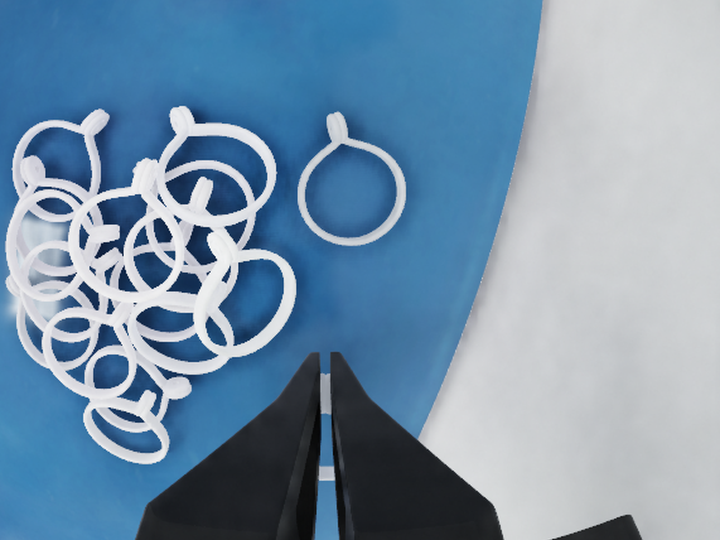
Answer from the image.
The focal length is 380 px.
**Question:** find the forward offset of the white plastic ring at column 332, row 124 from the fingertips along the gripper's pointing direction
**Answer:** Approximately 60 millimeters.

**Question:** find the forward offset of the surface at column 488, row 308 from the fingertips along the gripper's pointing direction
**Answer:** Approximately 58 millimeters.

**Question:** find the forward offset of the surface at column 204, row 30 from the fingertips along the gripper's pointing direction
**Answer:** Approximately 75 millimeters.

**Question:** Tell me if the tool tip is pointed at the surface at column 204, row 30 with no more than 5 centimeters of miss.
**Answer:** Nope.

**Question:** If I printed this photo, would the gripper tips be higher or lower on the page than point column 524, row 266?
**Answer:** Lower.

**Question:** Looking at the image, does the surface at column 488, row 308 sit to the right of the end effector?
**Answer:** Yep.

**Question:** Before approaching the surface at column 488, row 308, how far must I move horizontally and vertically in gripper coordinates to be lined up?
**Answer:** Right 80 millimeters and down 15 millimeters.

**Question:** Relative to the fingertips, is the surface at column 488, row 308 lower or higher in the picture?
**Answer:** Higher.

